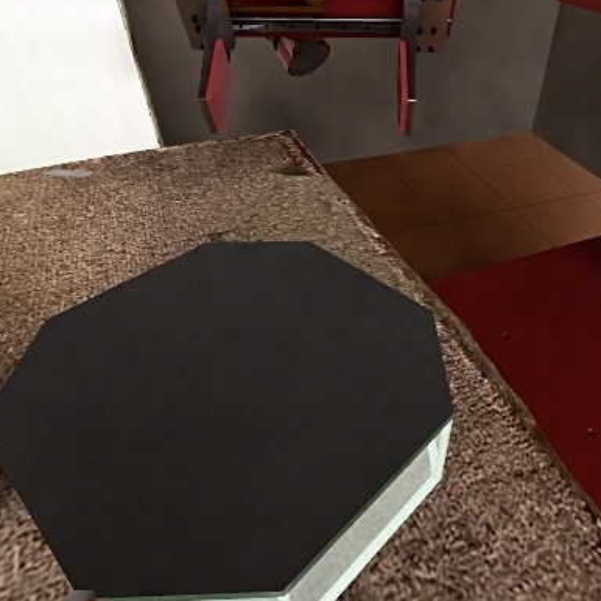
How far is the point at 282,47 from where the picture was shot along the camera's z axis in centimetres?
66.7

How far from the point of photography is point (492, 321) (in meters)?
0.801

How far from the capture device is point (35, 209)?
1.170 feet

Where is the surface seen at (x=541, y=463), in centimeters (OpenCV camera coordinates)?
(9.3, 6.1, 18.2)

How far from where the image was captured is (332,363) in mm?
176

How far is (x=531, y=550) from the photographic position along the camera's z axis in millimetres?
159

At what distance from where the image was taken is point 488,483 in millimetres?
178

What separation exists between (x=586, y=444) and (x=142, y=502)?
2.116ft

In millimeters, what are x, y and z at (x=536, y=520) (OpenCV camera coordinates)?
(83, 76, 166)

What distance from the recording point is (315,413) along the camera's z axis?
16.1 cm

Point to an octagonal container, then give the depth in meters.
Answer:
(144,435), 0.162 meters

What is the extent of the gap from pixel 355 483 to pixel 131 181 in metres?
0.304

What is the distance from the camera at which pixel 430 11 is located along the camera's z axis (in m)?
0.268
